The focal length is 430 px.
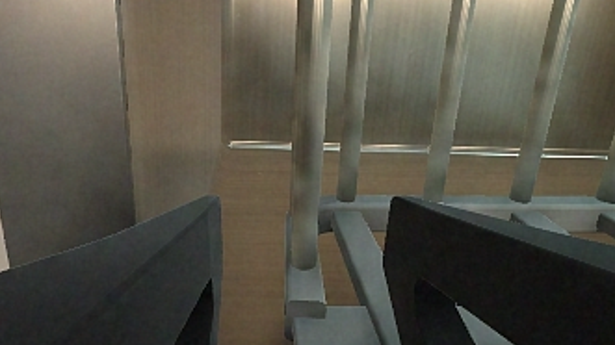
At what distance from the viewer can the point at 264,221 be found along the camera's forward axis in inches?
7.48

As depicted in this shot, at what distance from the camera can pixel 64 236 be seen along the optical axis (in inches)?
2.77

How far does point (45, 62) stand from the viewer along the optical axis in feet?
0.197

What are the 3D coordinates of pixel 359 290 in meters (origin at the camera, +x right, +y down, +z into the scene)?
(0.011, 0.028, 0.105)

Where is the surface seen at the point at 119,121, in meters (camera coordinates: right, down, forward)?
(-0.030, -0.008, 0.065)

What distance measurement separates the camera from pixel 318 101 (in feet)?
0.292

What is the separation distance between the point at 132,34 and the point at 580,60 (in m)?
0.310

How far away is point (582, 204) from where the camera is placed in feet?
0.499

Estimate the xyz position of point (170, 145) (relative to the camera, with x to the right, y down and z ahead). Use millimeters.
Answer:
(-35, -7, 101)

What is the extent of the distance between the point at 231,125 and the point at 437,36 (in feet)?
0.470

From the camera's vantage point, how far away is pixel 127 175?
68 mm

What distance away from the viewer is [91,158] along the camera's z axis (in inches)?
2.60

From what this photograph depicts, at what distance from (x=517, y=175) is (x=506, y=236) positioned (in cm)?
11.7

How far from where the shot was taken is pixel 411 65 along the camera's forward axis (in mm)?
282

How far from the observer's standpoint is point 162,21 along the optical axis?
8.9 centimetres
